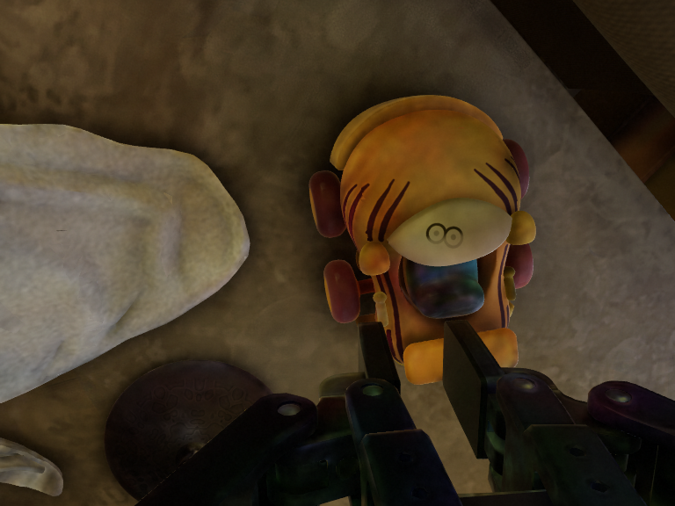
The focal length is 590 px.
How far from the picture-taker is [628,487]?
90 mm

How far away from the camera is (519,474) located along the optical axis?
112 millimetres

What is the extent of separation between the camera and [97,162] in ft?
0.785

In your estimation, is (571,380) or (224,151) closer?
(224,151)

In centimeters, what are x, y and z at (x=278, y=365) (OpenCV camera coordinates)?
(-3.1, 5.9, 30.4)

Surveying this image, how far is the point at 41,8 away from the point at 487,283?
0.716 ft

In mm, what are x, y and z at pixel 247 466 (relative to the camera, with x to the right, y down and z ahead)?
(-16, 38, 103)

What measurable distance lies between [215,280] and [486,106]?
0.152 m

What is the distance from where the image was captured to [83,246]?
0.244 metres

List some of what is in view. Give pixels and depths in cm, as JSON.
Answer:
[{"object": "orange toy", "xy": [439, 180], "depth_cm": 22.7}]

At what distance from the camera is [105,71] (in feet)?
0.821

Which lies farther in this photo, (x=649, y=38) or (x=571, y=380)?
(x=571, y=380)

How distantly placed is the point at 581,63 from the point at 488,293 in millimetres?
576

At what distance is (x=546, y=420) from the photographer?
115 mm

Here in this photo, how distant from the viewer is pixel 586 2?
0.224 meters

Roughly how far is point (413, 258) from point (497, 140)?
2.40 inches

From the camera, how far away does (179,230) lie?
0.881ft

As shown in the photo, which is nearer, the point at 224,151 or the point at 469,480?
the point at 224,151
